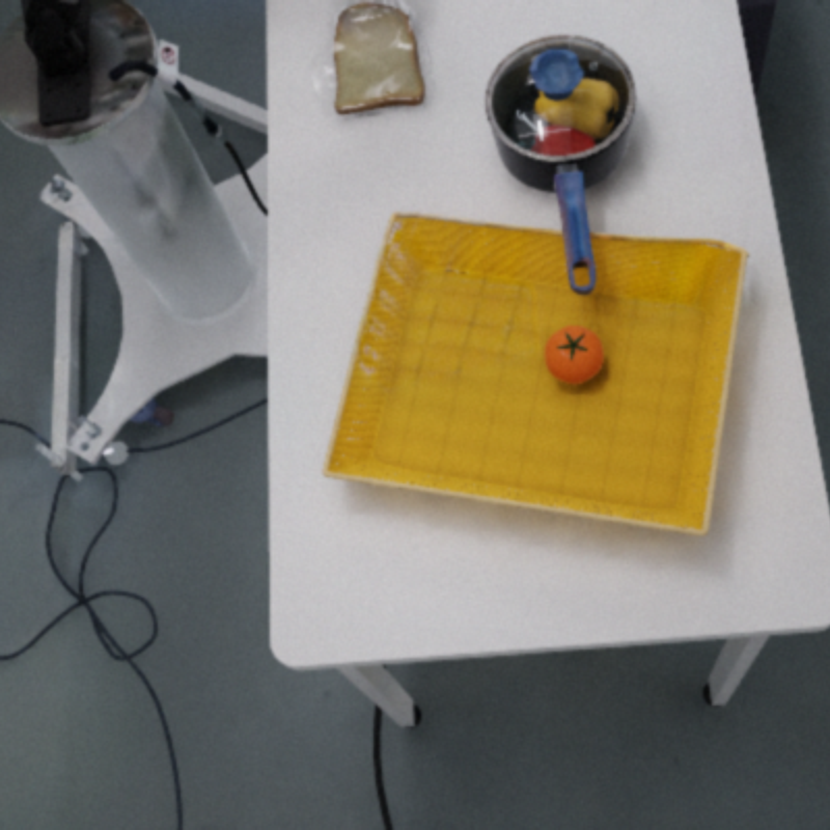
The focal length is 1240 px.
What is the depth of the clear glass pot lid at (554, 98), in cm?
141.5
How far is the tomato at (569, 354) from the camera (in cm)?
134.3
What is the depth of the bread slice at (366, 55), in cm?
157.3
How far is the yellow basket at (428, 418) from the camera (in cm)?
135.6
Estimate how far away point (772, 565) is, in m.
1.29
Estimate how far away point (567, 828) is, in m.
1.93
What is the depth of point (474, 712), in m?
2.02
